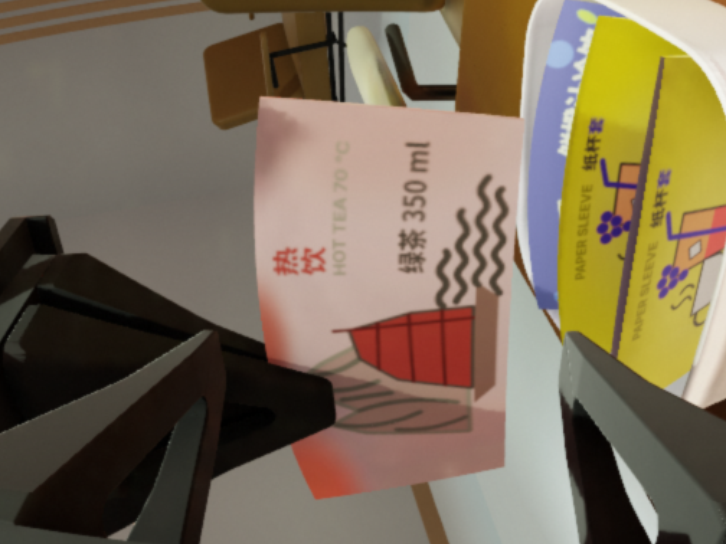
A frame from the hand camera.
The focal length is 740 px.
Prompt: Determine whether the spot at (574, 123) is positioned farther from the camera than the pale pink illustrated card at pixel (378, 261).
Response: yes

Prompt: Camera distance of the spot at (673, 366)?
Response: 22.8 cm

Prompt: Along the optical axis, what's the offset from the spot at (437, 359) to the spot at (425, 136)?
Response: -2.8 cm

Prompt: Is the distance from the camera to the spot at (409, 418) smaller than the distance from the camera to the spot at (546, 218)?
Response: yes

